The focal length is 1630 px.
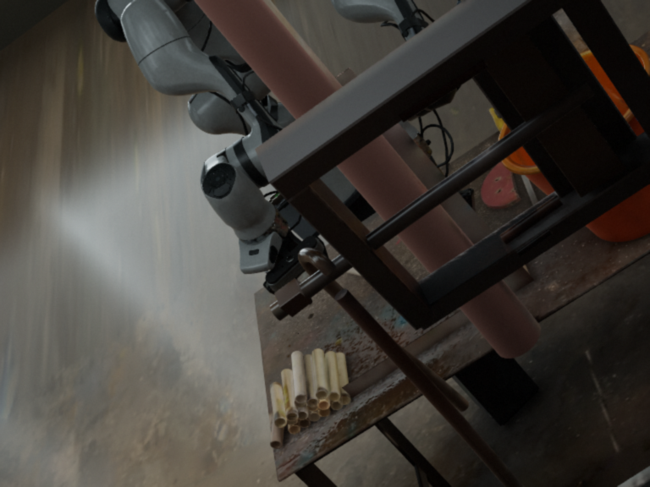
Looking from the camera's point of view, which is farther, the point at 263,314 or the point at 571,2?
the point at 263,314

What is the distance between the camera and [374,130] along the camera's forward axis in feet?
6.534

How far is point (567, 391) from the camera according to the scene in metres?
3.830

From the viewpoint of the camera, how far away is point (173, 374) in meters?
4.967

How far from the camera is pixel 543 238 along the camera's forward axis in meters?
2.224

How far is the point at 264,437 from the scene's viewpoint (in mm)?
4459

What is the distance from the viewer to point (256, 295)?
3.436 meters

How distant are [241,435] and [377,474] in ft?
1.972

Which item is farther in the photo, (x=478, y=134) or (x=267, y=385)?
(x=478, y=134)

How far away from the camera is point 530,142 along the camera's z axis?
2.161 m

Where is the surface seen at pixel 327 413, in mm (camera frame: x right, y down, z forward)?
(4, 313, 3000)

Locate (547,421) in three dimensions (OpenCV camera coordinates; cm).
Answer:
(52.0, 41.7, 380.3)

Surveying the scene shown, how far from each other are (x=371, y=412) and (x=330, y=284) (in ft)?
2.427

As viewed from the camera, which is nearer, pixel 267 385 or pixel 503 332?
pixel 503 332

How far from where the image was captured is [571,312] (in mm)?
4013

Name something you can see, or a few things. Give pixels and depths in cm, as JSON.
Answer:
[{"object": "pink half disc", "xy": [502, 184], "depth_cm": 314.5}]

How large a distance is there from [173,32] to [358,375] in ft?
2.360

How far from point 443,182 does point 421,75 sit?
214mm
